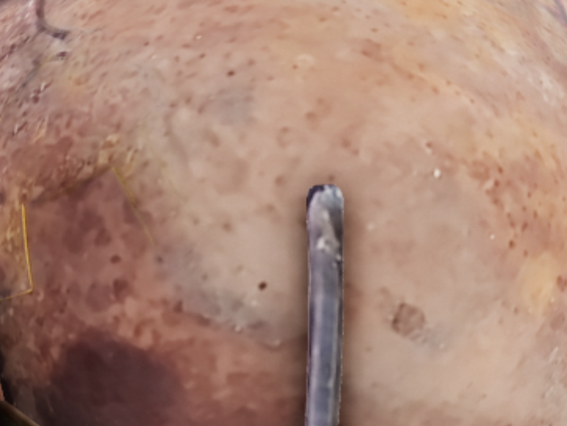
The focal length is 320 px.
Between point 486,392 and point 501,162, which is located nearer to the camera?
point 486,392

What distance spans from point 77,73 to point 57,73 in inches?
0.59

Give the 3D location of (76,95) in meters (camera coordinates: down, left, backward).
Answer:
(-0.059, 0.098, -0.124)

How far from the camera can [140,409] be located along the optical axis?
100 millimetres

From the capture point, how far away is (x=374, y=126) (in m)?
0.127

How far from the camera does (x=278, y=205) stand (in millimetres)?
118

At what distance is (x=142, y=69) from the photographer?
0.417 ft

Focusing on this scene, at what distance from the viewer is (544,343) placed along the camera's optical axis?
0.113m

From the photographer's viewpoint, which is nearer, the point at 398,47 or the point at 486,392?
the point at 486,392

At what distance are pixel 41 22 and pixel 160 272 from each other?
0.178m

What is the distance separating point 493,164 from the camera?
128 millimetres

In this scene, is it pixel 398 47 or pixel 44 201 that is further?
pixel 398 47

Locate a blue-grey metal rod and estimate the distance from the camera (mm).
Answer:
(322, 374), 96 mm

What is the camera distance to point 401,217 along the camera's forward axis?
12.0 centimetres

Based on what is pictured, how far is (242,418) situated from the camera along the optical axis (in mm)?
102

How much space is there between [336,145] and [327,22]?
0.220 ft

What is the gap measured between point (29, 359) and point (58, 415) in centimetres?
2.9

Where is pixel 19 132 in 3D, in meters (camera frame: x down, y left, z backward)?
(-0.044, 0.131, -0.119)
